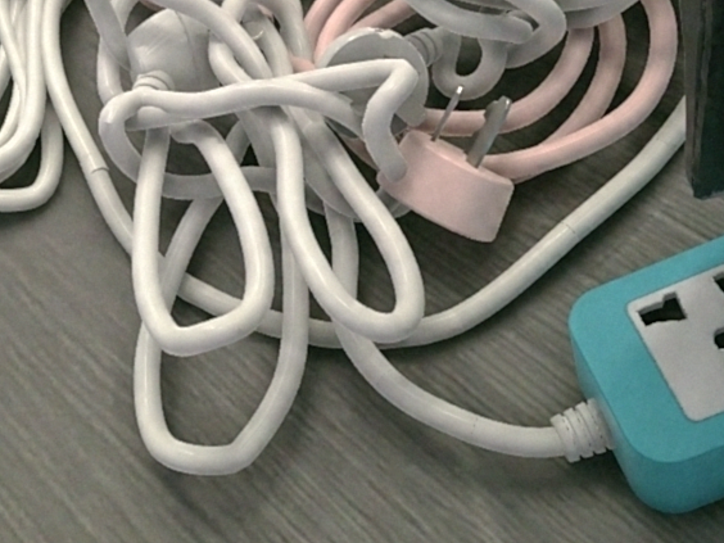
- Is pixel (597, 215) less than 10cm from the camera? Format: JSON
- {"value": false}
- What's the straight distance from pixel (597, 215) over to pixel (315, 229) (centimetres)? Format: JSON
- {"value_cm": 8.5}
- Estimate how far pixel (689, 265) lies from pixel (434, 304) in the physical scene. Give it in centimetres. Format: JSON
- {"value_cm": 7.6}
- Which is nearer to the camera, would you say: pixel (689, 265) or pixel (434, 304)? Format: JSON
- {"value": "pixel (689, 265)"}
